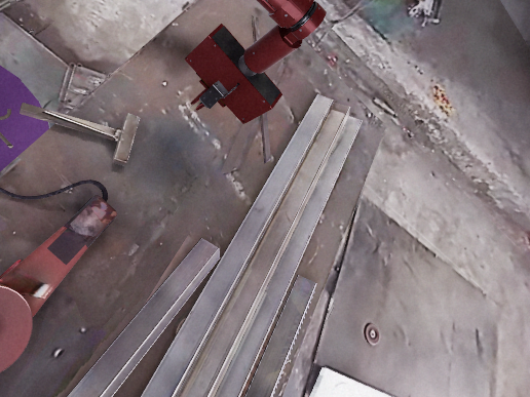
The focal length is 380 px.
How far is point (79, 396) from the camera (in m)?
0.56
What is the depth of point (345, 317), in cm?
182.5
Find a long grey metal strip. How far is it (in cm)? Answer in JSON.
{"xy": [113, 372], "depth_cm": 57.8}
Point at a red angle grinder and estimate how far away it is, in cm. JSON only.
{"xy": [4, 326], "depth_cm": 48.9}
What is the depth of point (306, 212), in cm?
88.0
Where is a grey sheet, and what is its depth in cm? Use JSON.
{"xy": [381, 275], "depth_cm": 203.0}
